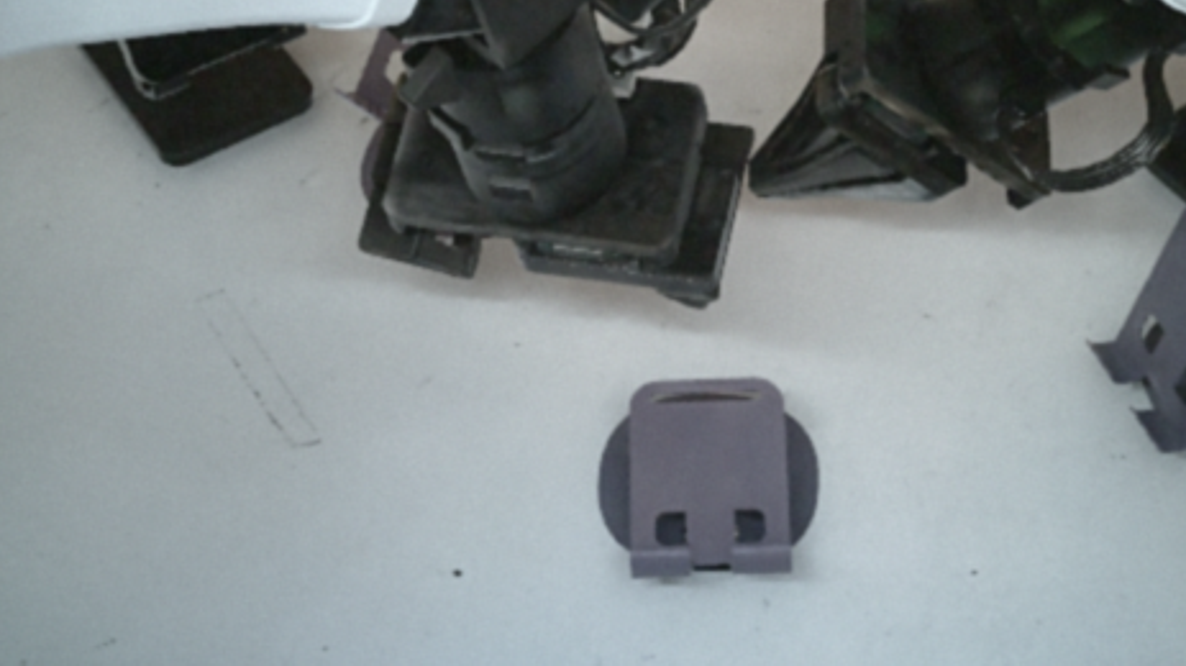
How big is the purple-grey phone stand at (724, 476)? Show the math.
Real size ≈ 8.3 cm
Edge pixels: (599, 481), (819, 473)
Size in the image = √((819 − 599)² + (481 − 473)²) = 220 px
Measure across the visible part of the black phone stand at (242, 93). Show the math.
Real size ≈ 7.9 cm
Edge pixels: (120, 105), (312, 87)
Size in the image = √((312 − 120)² + (105 − 87)²) = 193 px
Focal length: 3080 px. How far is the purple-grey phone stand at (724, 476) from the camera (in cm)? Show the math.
Distance = focal length × real size / size in the image = 3080 × 8.3 / 220 = 116.2 cm
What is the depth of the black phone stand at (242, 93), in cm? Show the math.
Distance = focal length × real size / size in the image = 3080 × 7.9 / 193 = 126.1 cm
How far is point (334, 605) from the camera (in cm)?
112.6
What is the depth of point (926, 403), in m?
1.194
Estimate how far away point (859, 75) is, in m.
1.074
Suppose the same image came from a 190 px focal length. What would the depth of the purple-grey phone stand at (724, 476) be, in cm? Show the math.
Distance = focal length × real size / size in the image = 190 × 8.3 / 220 = 7.2 cm
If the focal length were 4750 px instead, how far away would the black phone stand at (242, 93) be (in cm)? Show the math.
Distance = focal length × real size / size in the image = 4750 × 7.9 / 193 = 194.4 cm
